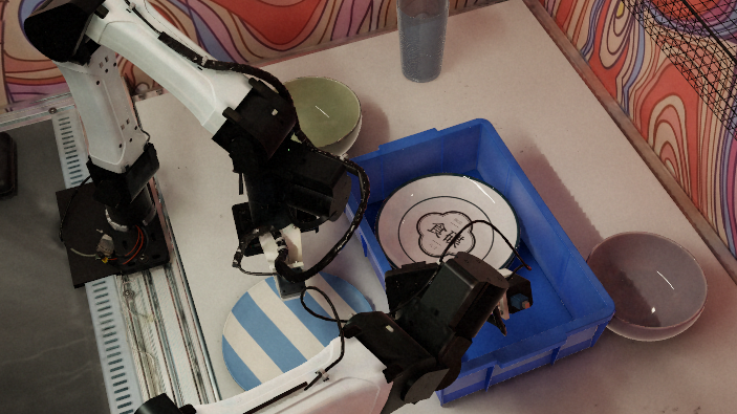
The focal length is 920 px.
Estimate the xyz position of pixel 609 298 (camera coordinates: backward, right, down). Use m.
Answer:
(-1.127, 0.294, 0.111)

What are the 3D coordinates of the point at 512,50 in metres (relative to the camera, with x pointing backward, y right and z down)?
(-1.556, 0.242, -0.263)

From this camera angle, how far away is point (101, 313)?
4.092 ft

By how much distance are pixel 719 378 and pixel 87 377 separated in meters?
0.81

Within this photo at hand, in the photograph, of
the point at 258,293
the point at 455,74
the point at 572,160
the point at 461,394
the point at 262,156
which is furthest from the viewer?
the point at 455,74

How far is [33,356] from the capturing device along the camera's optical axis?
121.5cm

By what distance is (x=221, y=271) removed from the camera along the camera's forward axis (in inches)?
50.64

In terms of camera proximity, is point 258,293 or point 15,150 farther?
point 15,150

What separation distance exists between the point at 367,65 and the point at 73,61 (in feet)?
1.96

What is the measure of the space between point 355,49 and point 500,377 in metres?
0.66

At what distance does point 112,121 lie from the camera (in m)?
1.15

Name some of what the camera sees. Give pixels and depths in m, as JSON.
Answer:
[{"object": "greyish purple bowl", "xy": [649, 279], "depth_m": 1.246}, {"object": "translucent blue-grey container", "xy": [423, 6], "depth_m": 1.478}]

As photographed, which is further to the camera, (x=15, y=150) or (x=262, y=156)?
(x=15, y=150)

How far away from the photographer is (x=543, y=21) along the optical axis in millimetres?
1623

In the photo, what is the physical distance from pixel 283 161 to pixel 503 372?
38.2 centimetres

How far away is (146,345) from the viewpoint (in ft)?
4.00

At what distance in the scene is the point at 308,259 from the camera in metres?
1.30

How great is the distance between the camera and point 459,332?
33.35 inches
